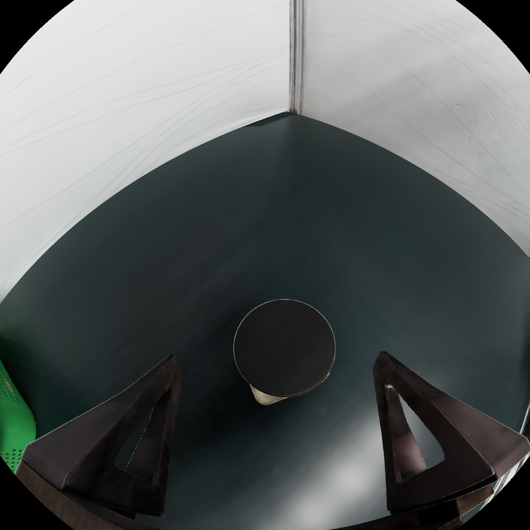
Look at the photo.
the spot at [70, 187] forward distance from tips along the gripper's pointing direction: 8.9 in
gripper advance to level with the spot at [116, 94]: 10.1 in
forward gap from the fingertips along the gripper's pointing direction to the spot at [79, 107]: 8.3 in
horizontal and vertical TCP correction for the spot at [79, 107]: 11.4 in to the left, 8.2 in up
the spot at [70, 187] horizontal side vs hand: Left
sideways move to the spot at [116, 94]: 9.7 in to the left
